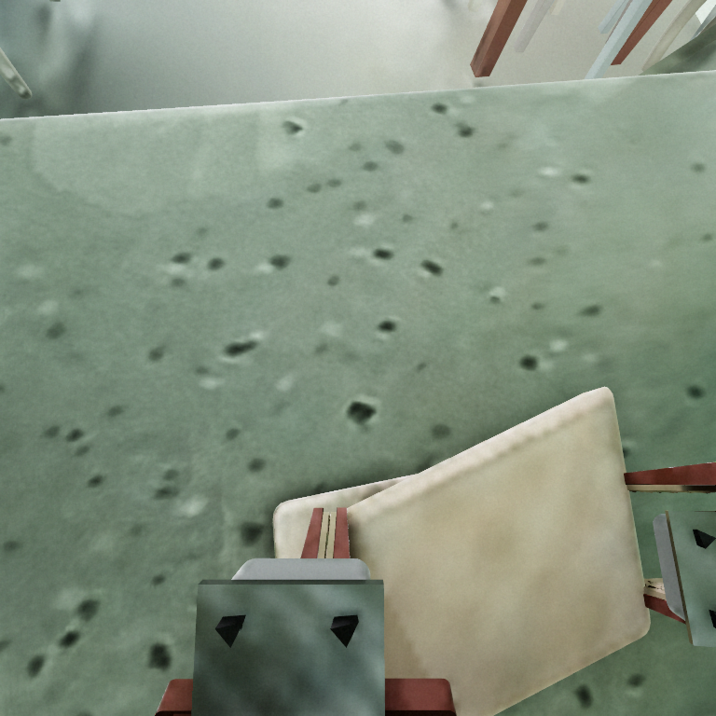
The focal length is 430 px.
Which of the spot at pixel (587, 433) and the spot at pixel (300, 689) is at the front, depth-wise? spot at pixel (300, 689)
quick q: the spot at pixel (507, 485) under 35 centimetres from the cam? Yes
Judging from the image, how far is the spot at pixel (633, 475) from the spot at pixel (480, 612) (centimetres)? Number only. 7.8
Straight-line distance, the spot at pixel (300, 689) to the spot at pixel (585, 654) (centimetres)? Number only. 13.6
Tell me how far it is between the spot at pixel (587, 433) and the spot at pixel (507, 485). [centimetres] Number only. 4.1
From the camera, how far is the spot at pixel (480, 612) (centimetres)? Number only. 14.9
Camera distance of the spot at pixel (633, 475) (centimetres)? Number only. 16.5
How far does the camera sit from the spot at pixel (585, 654) (centimetres)? Number only. 15.0
